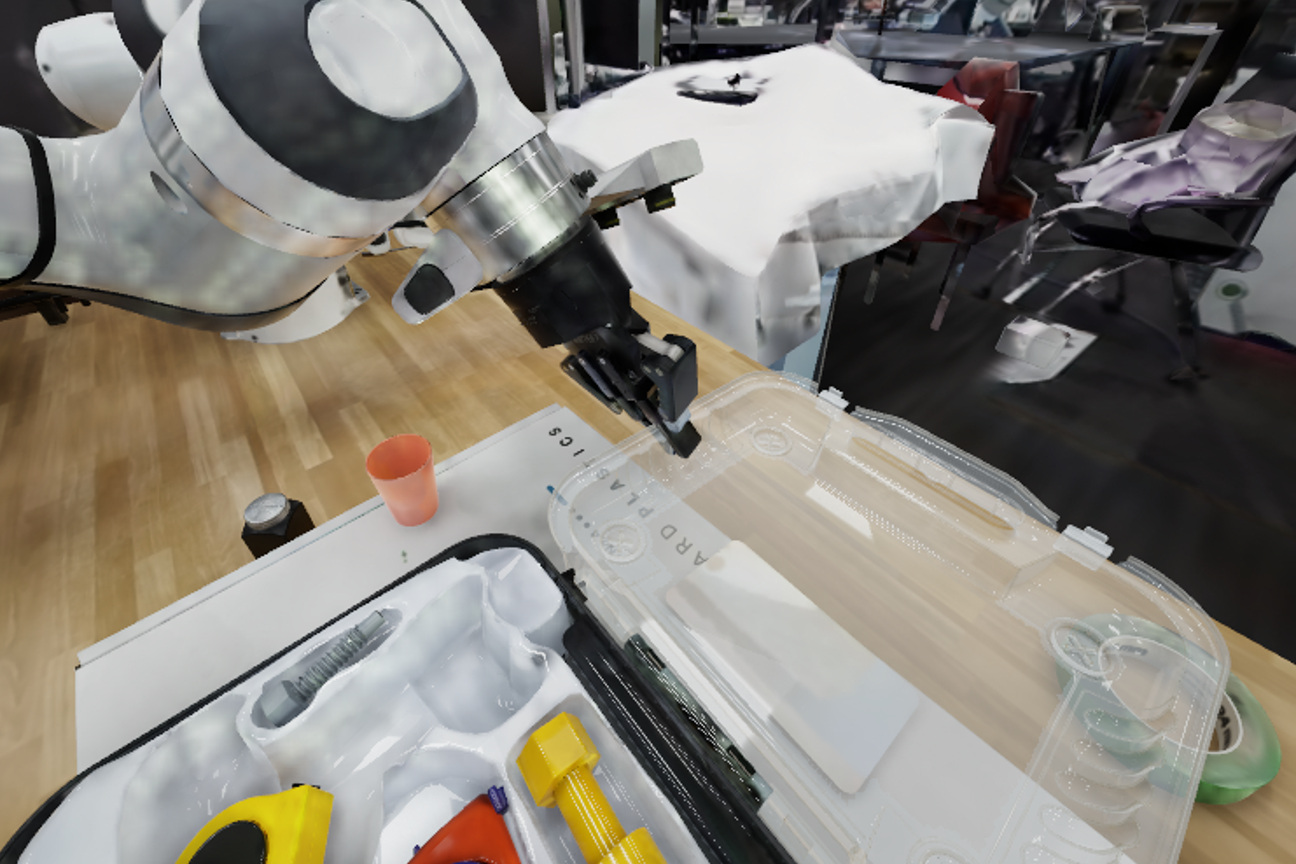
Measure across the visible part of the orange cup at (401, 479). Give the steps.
Real size ≈ 6.0 cm
Edge pixels: (395, 435), (408, 526)
Apparent size = √((408 − 395)² + (526 − 435)²) = 92 px
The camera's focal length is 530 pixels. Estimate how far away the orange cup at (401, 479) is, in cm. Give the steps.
Distance from the camera = focal length × real size ÷ apparent size = 530 × 6.0 ÷ 92 = 34.6 cm
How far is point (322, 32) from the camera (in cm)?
18.0
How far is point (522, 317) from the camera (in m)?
0.323
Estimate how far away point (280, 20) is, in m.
0.172
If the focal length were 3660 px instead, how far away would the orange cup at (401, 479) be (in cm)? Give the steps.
Distance from the camera = focal length × real size ÷ apparent size = 3660 × 6.0 ÷ 92 = 238.7 cm
